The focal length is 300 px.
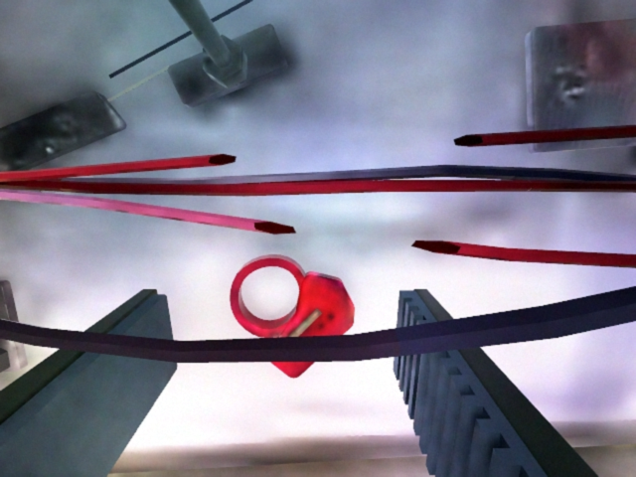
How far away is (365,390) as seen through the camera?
0.387 feet

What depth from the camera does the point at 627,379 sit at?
117 millimetres

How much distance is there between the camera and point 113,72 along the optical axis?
0.101 metres

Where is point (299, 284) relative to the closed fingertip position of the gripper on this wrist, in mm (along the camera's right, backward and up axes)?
(2, -25, 9)

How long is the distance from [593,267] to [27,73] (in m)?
0.213

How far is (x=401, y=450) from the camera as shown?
122 mm

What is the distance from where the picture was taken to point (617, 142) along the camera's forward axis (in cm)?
10.1

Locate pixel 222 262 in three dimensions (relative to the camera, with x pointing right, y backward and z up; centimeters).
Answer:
(-3.6, -11.0, -0.9)

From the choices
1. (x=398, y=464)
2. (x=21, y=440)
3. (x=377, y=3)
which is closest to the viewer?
(x=21, y=440)

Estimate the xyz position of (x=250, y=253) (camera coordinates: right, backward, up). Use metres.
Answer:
(-0.025, -0.110, -0.006)

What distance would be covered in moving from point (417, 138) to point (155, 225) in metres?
0.099

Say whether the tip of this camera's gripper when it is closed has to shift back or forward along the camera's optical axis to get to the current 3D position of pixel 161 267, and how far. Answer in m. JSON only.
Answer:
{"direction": "forward", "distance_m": 0.032}

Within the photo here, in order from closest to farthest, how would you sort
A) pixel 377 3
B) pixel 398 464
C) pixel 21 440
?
pixel 21 440 < pixel 377 3 < pixel 398 464

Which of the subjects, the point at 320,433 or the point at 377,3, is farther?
the point at 320,433

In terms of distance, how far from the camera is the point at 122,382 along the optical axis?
5.8cm

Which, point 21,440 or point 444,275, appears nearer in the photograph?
point 21,440

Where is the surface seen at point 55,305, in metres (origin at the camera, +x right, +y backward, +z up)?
(-0.100, -0.113, -0.025)

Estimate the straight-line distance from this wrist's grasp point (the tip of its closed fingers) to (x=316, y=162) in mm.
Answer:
59

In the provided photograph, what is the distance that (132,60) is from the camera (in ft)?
0.330

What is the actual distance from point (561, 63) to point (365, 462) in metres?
0.163

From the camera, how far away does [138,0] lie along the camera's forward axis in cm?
9.8

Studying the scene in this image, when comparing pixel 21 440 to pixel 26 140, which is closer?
pixel 21 440

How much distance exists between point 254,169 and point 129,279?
0.206ft

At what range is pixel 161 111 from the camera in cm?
10.3

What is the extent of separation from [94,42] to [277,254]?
0.094m

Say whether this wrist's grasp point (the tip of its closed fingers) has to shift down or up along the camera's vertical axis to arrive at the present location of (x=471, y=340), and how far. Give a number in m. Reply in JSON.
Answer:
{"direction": "up", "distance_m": 0.018}

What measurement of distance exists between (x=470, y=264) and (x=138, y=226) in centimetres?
12.3
